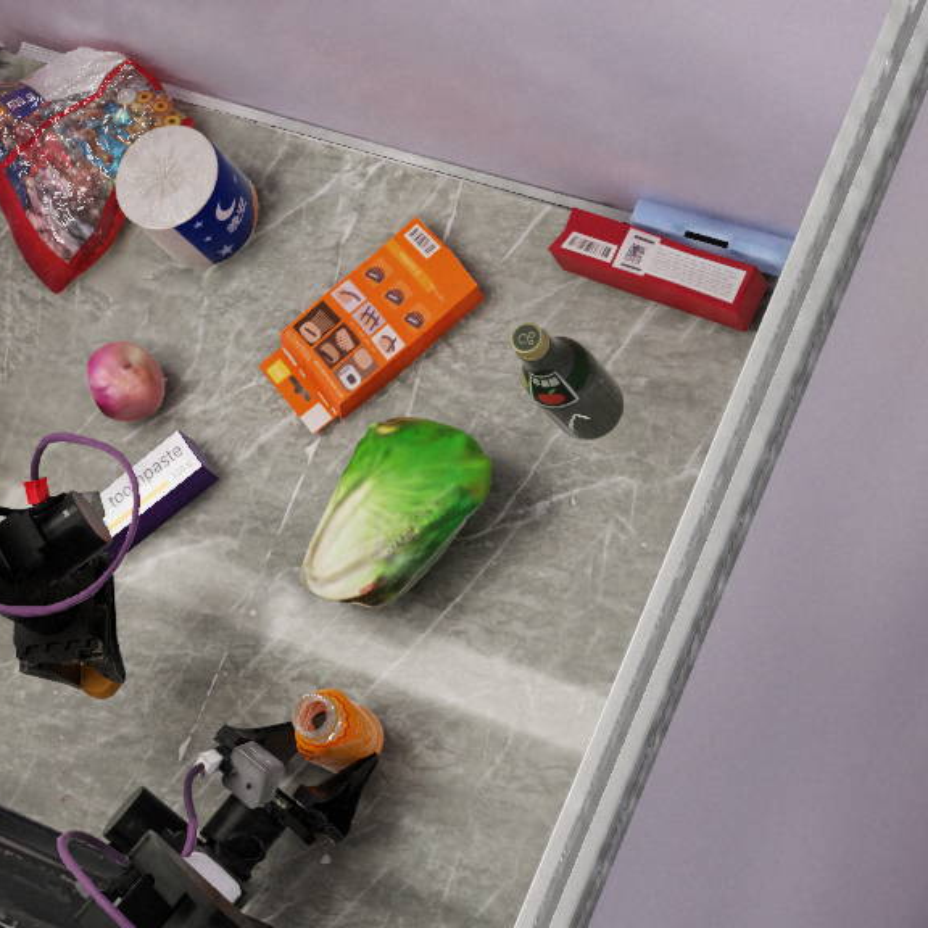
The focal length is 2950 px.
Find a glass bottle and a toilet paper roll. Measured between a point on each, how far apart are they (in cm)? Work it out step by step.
Glass bottle: pixel (575, 381), depth ≈ 252.5 cm
Toilet paper roll: pixel (176, 187), depth ≈ 277.9 cm
Difference in the image plane ≈ 38.6 cm
Depth difference = 277.9 − 252.5 = 25.4 cm
Total distance = √(difference in the image plane² + depth difference²) = √(38.6² + 25.4²) = 46.2 cm
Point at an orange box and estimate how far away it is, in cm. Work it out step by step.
Position in the image: (321, 347)
Edge pixels: (285, 399), (454, 256)
Span in the image = √((454 − 285)² + (399 − 256)²) = 221 px
Real span ≈ 20.7 cm
Depth = focal length × real span / span in the image = 2950 × 20.7 / 221 = 276.3 cm
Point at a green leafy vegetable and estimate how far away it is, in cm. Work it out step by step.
Position in the image: (422, 484)
Edge pixels: (355, 603), (444, 424)
Span in the image = √((444 − 355)² + (603 − 424)²) = 200 px
Real span ≈ 17.8 cm
Depth = focal length × real span / span in the image = 2950 × 17.8 / 200 = 262.6 cm
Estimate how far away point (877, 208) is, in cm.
168.3
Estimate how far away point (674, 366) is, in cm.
261.8
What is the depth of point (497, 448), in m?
2.668
